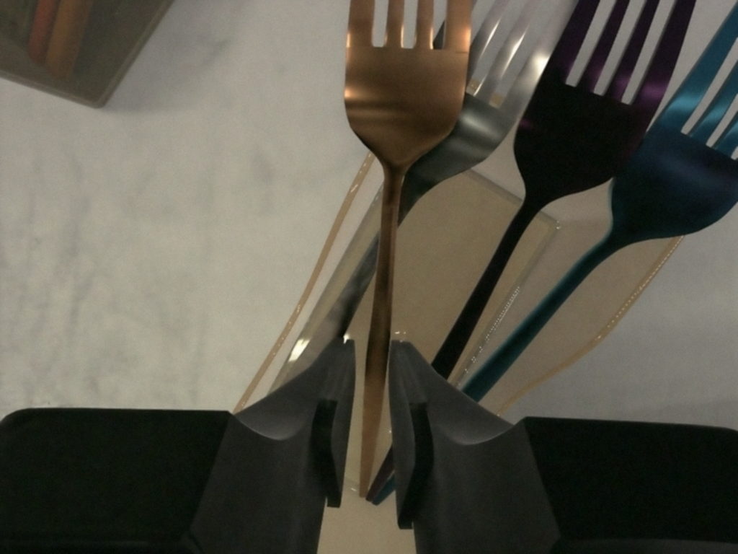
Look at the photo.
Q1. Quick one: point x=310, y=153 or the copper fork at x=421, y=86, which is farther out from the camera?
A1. Point x=310, y=153.

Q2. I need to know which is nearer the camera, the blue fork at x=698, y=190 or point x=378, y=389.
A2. The blue fork at x=698, y=190.

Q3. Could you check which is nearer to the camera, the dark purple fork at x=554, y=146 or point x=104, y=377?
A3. The dark purple fork at x=554, y=146.

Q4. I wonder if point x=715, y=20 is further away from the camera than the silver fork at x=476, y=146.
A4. Yes.

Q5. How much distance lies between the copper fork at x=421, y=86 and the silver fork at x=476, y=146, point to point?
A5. Roughly 20 millimeters.

